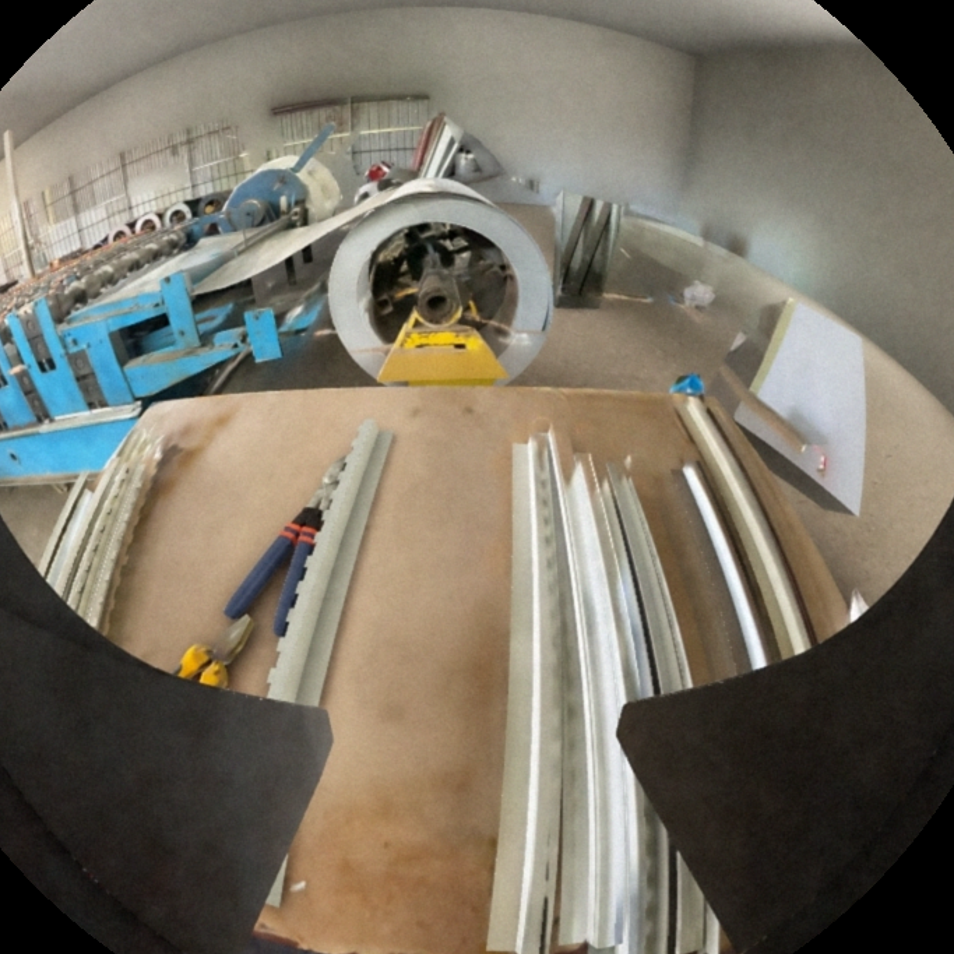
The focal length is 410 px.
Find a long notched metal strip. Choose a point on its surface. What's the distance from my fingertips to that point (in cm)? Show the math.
Where the fingertips would meet: at (477, 730), depth ≈ 8.6 cm
Long notched metal strip: at (299, 646), depth ≈ 32.2 cm
Forward = object depth - fingertip depth = 32.2 - 8.6 = 23.6 cm
Right of the fingertips ≈ -14.3 cm
Down from the fingertips ≈ 9.3 cm
Straight-line distance = √(forward² + right² + down²) = √(23.6² + (-14.3)² + 9.3²) = 29.1 cm
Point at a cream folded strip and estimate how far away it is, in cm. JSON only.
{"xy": [713, 447], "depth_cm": 53.9}
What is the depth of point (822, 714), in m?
0.029
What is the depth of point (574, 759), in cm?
26.5
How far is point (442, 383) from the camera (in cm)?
124.7
